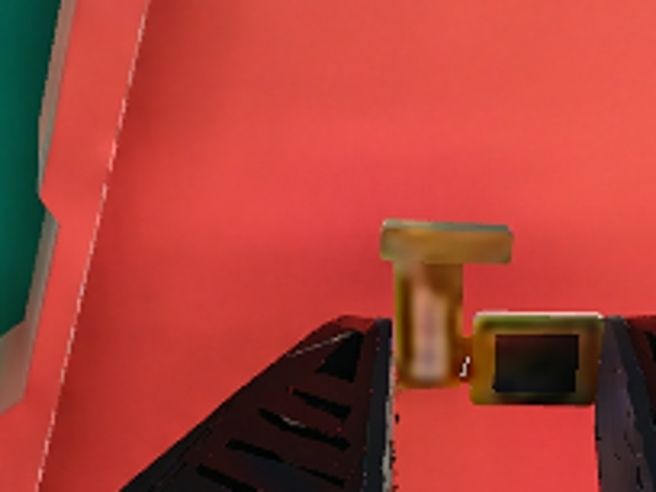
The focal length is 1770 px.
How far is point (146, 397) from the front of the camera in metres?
0.157

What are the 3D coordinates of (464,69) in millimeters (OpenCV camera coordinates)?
(10, -13, 131)

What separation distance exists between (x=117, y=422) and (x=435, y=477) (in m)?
0.032

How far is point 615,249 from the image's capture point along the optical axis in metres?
0.148

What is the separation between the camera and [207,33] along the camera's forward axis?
0.415ft

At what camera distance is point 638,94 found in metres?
0.135

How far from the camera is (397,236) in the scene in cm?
11.3

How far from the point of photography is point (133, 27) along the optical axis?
0.391ft

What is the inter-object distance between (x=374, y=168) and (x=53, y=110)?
0.088 feet

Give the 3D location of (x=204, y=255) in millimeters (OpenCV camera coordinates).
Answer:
(-10, 1, 144)

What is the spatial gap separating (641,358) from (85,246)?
1.77 inches

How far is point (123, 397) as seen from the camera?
15.6 cm

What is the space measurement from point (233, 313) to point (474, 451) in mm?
32

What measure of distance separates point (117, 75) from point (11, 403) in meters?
0.038

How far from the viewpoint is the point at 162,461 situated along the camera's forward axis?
105 millimetres

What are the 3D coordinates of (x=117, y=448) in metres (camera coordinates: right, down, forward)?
(-0.019, 0.018, 0.162)

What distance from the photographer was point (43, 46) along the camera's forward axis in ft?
0.436
